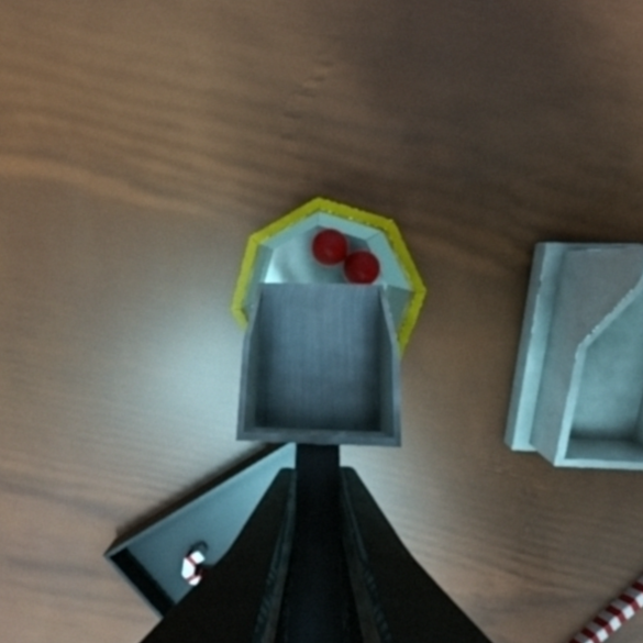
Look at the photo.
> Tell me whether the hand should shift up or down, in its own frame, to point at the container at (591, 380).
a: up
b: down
b
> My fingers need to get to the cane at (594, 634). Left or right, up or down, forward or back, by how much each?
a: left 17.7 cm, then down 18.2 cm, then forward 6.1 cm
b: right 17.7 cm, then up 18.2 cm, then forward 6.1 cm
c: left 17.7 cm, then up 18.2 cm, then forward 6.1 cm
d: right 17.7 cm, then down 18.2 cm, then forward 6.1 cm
d
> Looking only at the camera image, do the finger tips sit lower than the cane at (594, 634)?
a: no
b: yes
a
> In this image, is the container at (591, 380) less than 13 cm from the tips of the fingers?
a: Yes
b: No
b
